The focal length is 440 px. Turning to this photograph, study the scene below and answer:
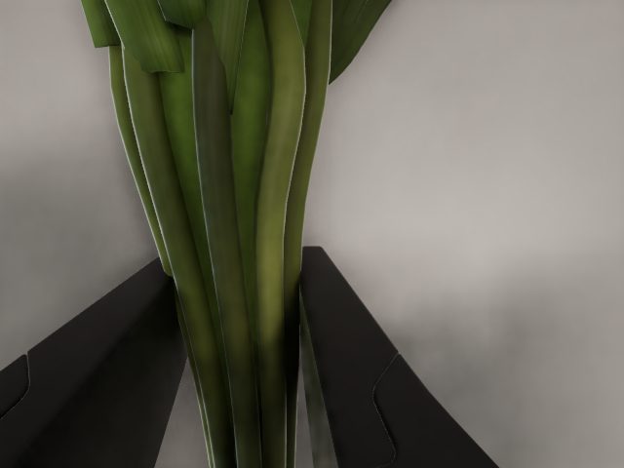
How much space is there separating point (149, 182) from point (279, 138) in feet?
0.069

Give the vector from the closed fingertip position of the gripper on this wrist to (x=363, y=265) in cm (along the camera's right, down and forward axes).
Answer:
(2.6, 0.1, 1.4)

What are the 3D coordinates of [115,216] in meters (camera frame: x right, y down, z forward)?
(-0.046, -0.004, 0.104)

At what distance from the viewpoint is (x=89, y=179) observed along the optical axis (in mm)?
104

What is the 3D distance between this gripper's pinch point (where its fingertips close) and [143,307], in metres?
0.027

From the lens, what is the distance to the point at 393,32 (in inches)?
4.11

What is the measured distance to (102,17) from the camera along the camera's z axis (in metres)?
0.068

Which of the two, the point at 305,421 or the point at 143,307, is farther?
the point at 305,421

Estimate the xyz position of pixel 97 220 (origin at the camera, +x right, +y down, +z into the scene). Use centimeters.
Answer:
(-5.1, -0.3, 10.4)

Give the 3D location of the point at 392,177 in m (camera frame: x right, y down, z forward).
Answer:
(0.019, -0.013, 0.104)

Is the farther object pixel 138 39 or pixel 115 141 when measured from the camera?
pixel 115 141

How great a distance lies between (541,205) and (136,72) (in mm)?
91

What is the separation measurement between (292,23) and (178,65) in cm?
1.8

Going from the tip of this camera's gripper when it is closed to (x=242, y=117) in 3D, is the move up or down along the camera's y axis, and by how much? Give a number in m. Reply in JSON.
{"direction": "up", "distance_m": 0.024}

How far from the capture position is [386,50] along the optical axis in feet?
0.343

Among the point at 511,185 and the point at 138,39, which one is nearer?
the point at 138,39

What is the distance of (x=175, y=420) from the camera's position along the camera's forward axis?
10.4cm

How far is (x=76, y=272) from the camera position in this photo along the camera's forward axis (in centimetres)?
10.4

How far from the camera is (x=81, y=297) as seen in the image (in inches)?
4.09

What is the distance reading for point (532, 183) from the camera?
4.10 inches

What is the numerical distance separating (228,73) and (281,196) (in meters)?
0.019

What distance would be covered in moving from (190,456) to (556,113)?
11.8 cm

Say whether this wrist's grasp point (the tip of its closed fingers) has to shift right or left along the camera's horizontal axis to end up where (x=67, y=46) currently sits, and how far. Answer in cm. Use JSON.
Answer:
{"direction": "left", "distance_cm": 4.4}

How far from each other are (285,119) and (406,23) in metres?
0.059

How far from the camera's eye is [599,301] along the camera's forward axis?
0.104 m
